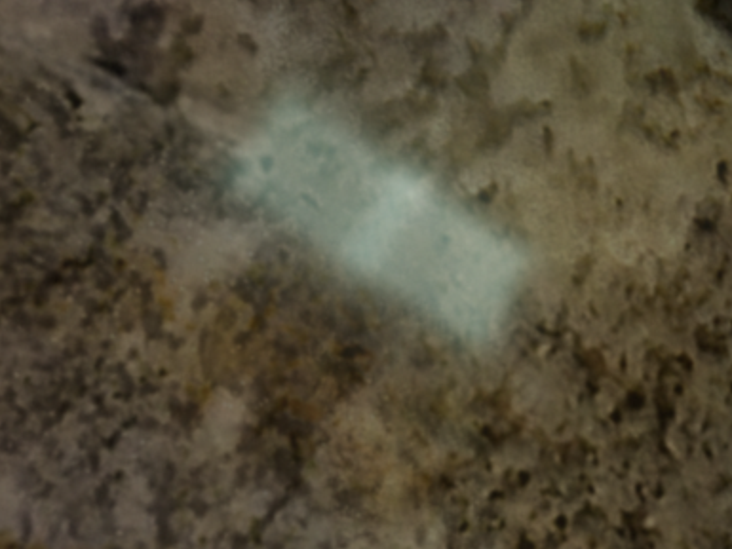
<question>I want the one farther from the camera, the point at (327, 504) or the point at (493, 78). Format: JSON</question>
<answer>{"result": "point at (493, 78)"}</answer>
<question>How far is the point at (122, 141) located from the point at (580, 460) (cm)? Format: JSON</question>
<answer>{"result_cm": 16.8}</answer>
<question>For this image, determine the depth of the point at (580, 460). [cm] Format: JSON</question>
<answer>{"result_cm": 33.7}</answer>
